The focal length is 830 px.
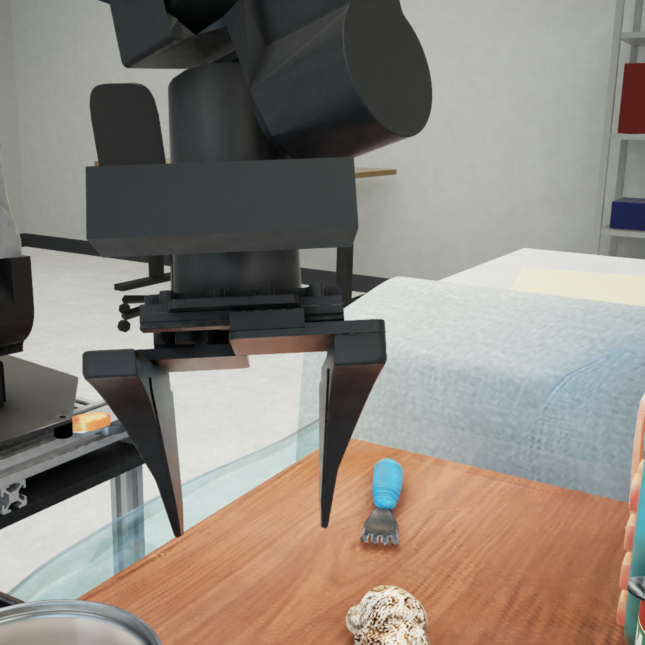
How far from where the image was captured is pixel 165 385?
395 mm

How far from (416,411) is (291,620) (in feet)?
1.198

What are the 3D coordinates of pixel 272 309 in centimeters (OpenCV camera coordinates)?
(-1.9, -0.5, 32.0)

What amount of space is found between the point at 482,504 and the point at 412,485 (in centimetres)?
5.9

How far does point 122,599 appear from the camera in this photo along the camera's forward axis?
1.610 ft

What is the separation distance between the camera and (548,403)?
74.6 cm

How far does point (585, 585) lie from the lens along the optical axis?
51.7 cm

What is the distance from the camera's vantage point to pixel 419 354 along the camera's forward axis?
2.659 ft

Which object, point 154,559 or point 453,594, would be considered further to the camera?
point 154,559

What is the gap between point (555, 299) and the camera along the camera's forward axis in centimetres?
81.6

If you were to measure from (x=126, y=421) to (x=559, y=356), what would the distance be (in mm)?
509

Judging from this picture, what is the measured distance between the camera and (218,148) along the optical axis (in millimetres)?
352

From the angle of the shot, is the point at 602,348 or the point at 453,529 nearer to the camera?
the point at 453,529

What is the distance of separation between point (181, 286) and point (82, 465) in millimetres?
339

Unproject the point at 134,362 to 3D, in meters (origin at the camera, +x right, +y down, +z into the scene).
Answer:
(-0.071, 0.015, 0.314)

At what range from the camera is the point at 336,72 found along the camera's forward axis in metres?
0.305

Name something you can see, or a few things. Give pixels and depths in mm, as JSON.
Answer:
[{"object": "fork", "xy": [385, 501], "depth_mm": 602}]

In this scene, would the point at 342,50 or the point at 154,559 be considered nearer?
the point at 342,50
